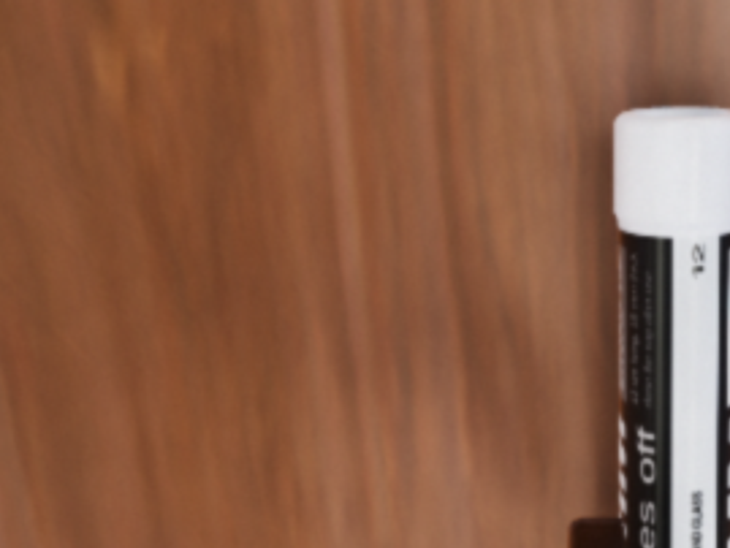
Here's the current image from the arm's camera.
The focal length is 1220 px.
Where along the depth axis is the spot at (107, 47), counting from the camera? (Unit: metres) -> 0.180 metres
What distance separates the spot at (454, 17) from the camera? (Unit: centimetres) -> 17.2 centimetres
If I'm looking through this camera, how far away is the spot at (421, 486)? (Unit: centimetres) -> 19.0 centimetres
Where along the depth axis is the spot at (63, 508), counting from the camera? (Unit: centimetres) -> 19.7 centimetres
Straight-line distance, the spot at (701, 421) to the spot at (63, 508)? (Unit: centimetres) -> 9.9 centimetres
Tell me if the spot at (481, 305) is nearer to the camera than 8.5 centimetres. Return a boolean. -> False
